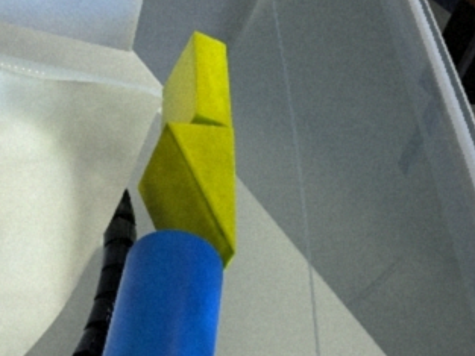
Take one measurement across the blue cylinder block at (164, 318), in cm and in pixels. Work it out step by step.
Physical size ≈ 2.8 cm
Edges: (114, 306), (216, 331)
Size in pixels = √((216 − 114)² + (331 − 306)²) = 105 px
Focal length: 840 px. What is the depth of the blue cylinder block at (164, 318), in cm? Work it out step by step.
Depth = focal length × physical size ÷ size in pixels = 840 × 2.8 ÷ 105 = 22.4 cm
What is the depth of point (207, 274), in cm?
23.0
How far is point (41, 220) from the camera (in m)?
0.255
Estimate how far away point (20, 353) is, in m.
0.217
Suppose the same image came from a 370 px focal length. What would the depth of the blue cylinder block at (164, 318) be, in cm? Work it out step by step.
Depth = focal length × physical size ÷ size in pixels = 370 × 2.8 ÷ 105 = 9.9 cm
